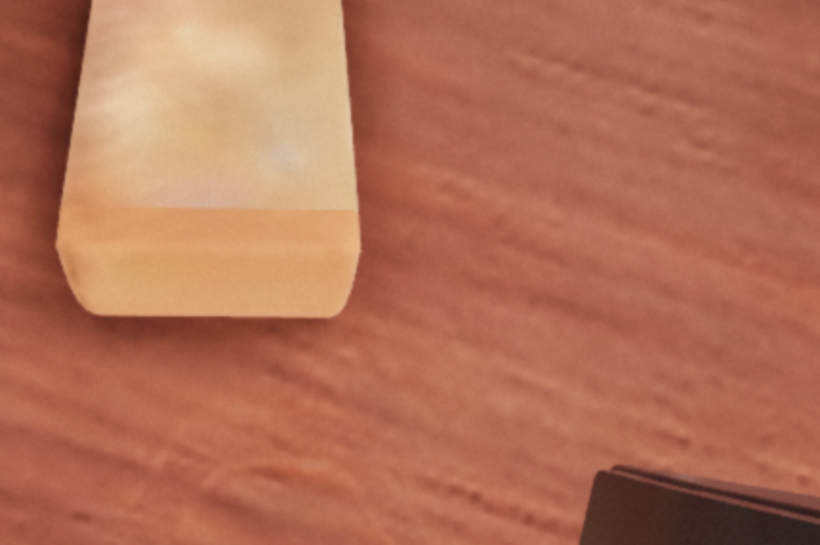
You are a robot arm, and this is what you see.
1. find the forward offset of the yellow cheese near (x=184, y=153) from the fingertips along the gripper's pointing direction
around 5.8 centimetres
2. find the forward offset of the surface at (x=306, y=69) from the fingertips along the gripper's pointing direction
around 7.3 centimetres
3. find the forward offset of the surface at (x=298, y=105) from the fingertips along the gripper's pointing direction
around 6.5 centimetres
